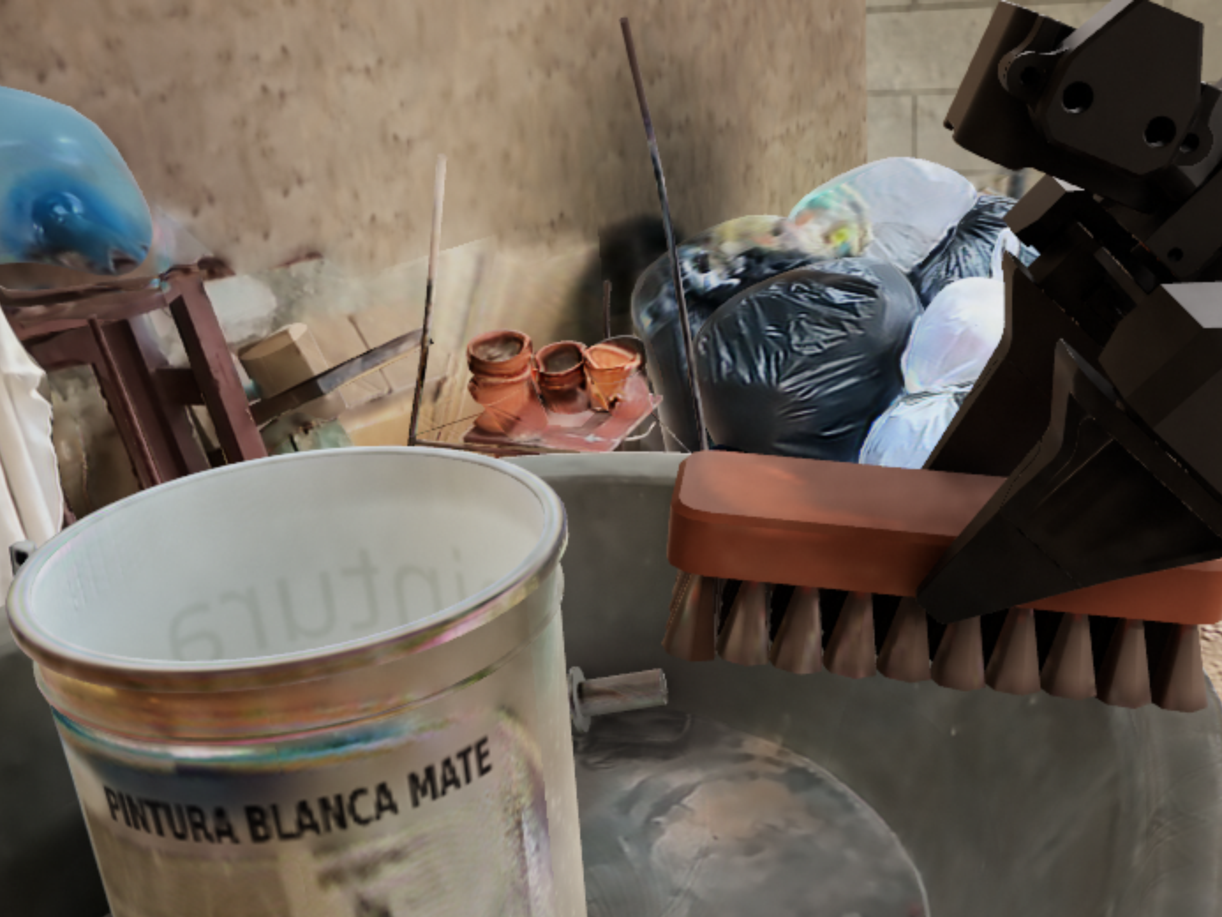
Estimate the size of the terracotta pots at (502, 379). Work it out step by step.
Actual size ≈ 16.1 cm
Opposite edges: (492, 329), (515, 440)
Size in the image = √((515 − 492)² + (440 − 329)²) = 113 px
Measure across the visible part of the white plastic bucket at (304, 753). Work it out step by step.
Actual size ≈ 15.5 cm
Opposite edges: (63, 752), (571, 725)
Size in the image = √((571 − 63)² + (752 − 725)²) = 509 px
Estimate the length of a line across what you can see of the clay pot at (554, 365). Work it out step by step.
Actual size ≈ 11.1 cm
Opposite edges: (558, 342), (564, 414)
Size in the image = √((564 − 558)² + (414 − 342)²) = 72 px
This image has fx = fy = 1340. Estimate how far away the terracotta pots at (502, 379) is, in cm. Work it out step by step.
Depth = focal length × actual size / size in the image = 1340 × 16.1 / 113 = 190.9 cm
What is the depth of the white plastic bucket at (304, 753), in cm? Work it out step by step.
Depth = focal length × actual size / size in the image = 1340 × 15.5 / 509 = 40.8 cm
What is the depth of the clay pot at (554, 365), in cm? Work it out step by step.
Depth = focal length × actual size / size in the image = 1340 × 11.1 / 72 = 206.6 cm
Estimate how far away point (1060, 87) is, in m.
0.27
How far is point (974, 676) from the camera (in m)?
0.34
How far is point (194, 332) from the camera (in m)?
1.83
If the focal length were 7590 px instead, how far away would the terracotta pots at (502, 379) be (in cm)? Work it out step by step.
Depth = focal length × actual size / size in the image = 7590 × 16.1 / 113 = 1081.4 cm
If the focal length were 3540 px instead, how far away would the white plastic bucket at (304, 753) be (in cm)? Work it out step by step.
Depth = focal length × actual size / size in the image = 3540 × 15.5 / 509 = 107.8 cm
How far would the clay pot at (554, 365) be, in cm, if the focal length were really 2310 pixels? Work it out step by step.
Depth = focal length × actual size / size in the image = 2310 × 11.1 / 72 = 356.1 cm
